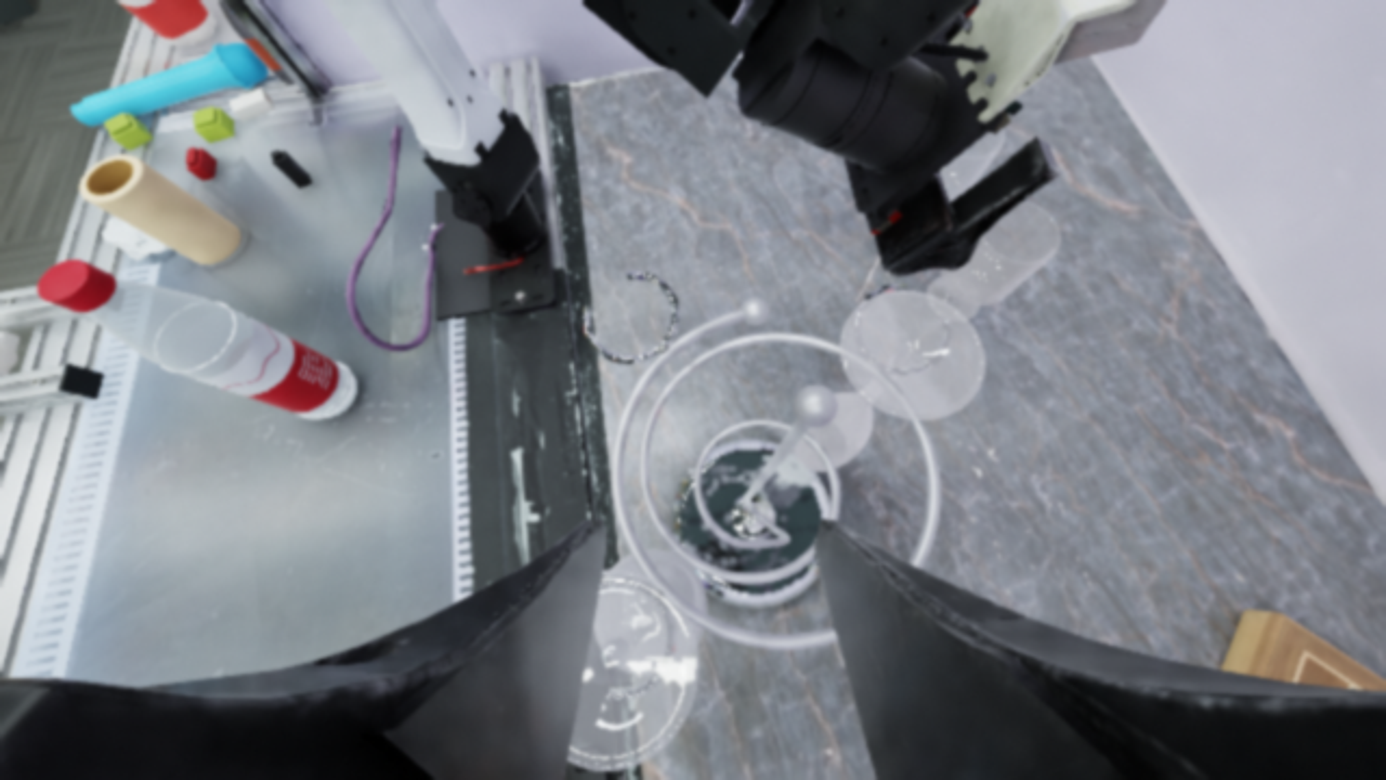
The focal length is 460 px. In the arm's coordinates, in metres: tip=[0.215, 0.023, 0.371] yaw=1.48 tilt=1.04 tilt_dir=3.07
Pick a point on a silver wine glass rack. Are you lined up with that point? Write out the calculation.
Silver wine glass rack: pixel (750, 553)
Spot straight below the gripper: (707, 539)
Gap right in the picture ≈ 0.037 m
Gap up in the picture ≈ -0.011 m
Picture right, in the arm's axes = (cos(yaw), sin(yaw)) = (cos(1.48), sin(1.48)) = (0.091, 0.996)
Picture up, in the arm's axes = (-sin(yaw), cos(yaw)) = (-0.996, 0.091)
Move = gap right × picture right + gap up × picture up = 0.037 × (0.091, 0.996) + (-0.011) × (-0.996, 0.091) = (0.014, 0.036) m
New position = tip + move = (0.215, 0.023) + (0.014, 0.036) = (0.229, 0.059) m
Length of the move = √(0.014² + 0.036²) = 0.039 m
Lined up (within 0.02 m)? 0.039 ≥ 0.02, so no
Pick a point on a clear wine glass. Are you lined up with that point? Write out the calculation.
Clear wine glass: pixel (934, 371)
Spot straight below the gripper: (707, 539)
Gap right in the picture ≈ 0.109 m
Gap up in the picture ≈ 0.072 m
Picture right, in the arm's axes = (cos(yaw), sin(yaw)) = (cos(1.48), sin(1.48)) = (0.091, 0.996)
Picture up, in the arm's axes = (-sin(yaw), cos(yaw)) = (-0.996, 0.091)
Move = gap right × picture right + gap up × picture up = 0.109 × (0.091, 0.996) + 0.072 × (-0.996, 0.091) = (-0.062, 0.115) m
New position = tip + move = (0.215, 0.023) + (-0.062, 0.115) = (0.153, 0.138) m
Length of the move = √((-0.062)² + 0.115²) = 0.131 m
Lined up (within 0.02 m)? 0.131 ≥ 0.02, so no
